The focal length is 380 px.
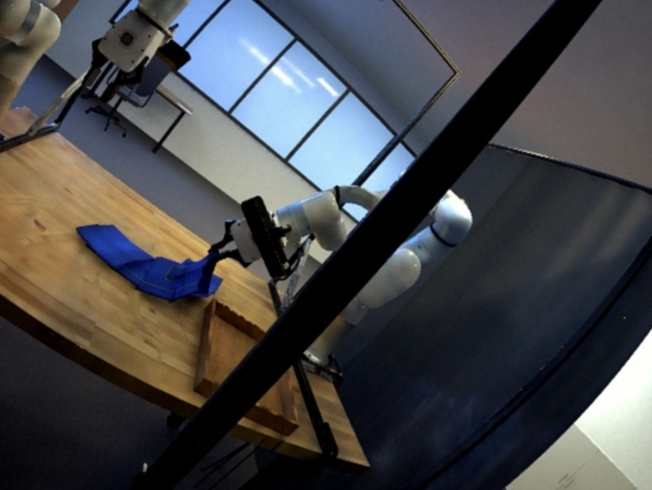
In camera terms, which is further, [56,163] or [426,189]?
[56,163]

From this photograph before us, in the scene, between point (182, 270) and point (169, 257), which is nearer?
point (182, 270)

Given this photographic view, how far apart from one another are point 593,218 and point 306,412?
105.1cm

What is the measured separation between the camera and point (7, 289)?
1.463ft

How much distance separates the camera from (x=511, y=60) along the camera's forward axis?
30.5 centimetres

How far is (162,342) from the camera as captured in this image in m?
0.671

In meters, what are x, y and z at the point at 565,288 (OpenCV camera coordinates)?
(0.716, 0.132, 0.995)

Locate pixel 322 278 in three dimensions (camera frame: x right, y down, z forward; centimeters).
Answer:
(-0.3, 3.0, 34.2)

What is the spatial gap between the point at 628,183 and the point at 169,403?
54.73 inches

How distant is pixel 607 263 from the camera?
921 mm

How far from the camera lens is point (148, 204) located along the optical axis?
1149 mm

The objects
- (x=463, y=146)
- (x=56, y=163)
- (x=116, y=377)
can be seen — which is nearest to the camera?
(x=463, y=146)

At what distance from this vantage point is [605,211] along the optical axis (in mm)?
1011

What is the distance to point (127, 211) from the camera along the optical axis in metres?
0.992

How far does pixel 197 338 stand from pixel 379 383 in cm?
83.9

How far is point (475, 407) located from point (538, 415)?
210 mm

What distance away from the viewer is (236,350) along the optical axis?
0.841m
